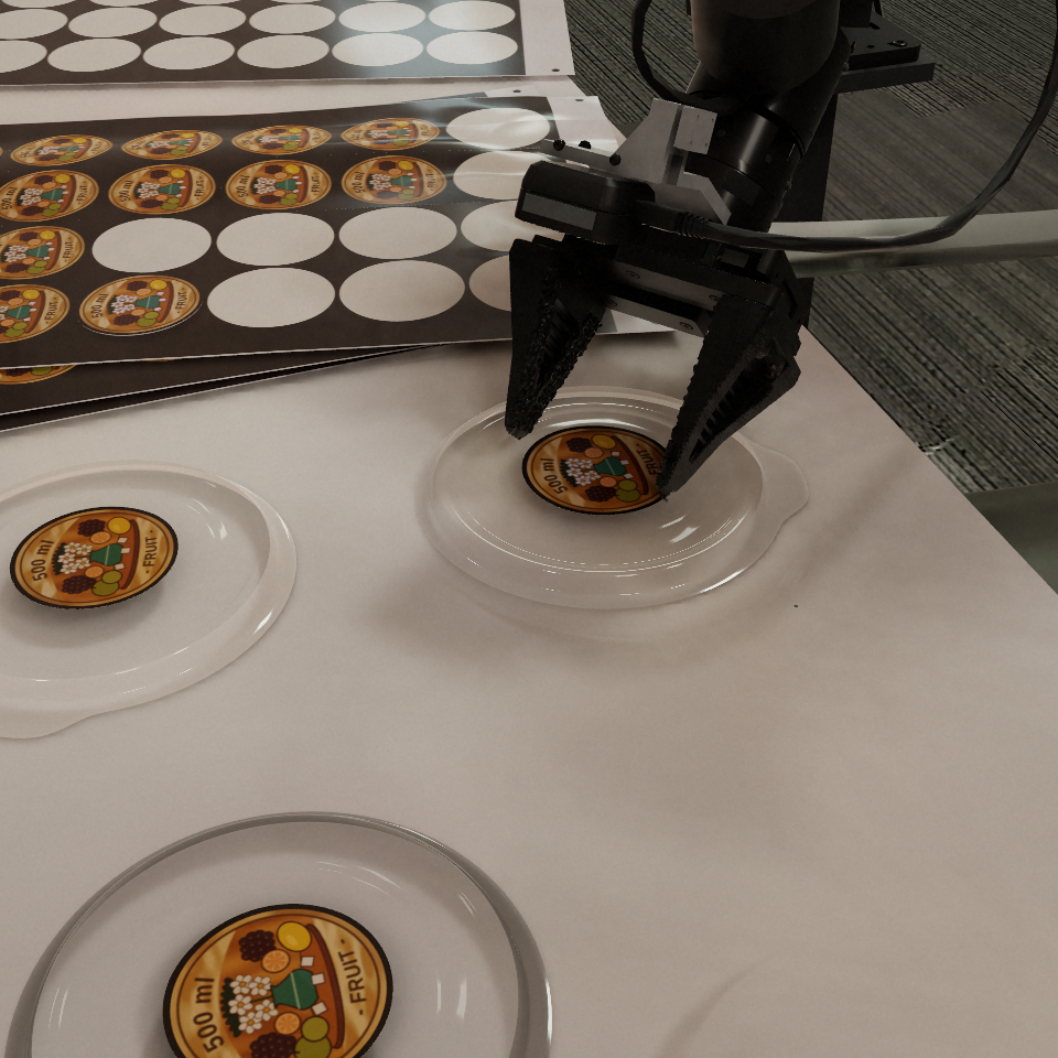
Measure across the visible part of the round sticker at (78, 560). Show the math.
Actual span ≈ 6.4 cm
Opposite edges: (9, 574), (177, 541)
Span in pixels = √((177 − 9)² + (574 − 541)²) = 171 px
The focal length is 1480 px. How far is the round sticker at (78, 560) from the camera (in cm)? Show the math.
Distance = focal length × actual span ÷ span in pixels = 1480 × 6.4 ÷ 171 = 55.4 cm
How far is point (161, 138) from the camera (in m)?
0.911
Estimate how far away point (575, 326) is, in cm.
65.1
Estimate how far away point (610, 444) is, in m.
0.630
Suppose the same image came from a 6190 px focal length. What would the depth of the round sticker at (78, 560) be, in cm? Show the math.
Distance = focal length × actual span ÷ span in pixels = 6190 × 6.4 ÷ 171 = 231.7 cm
